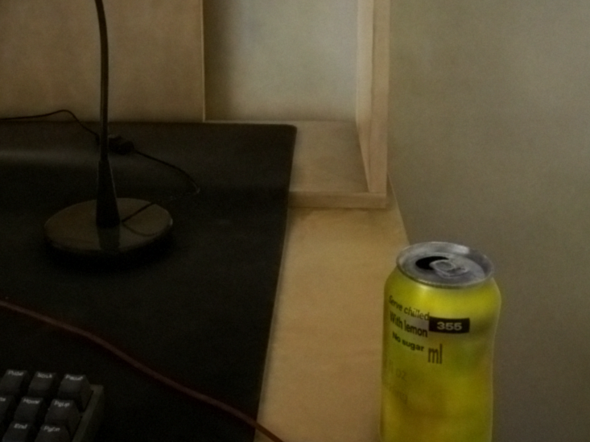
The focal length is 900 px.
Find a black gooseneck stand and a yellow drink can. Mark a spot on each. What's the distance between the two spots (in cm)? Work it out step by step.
Black gooseneck stand: at (90, 230), depth ≈ 81.3 cm
Yellow drink can: at (451, 415), depth ≈ 50.3 cm
Gap in the image plane ≈ 24.5 cm
Depth gap = 81.3 − 50.3 = 31.0 cm
Total distance = √(gap in the image plane² + depth gap²) = √(24.5² + 31.0²) = 39.5 cm
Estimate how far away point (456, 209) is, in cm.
120.3
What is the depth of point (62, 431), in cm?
51.4
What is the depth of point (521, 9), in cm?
112.8
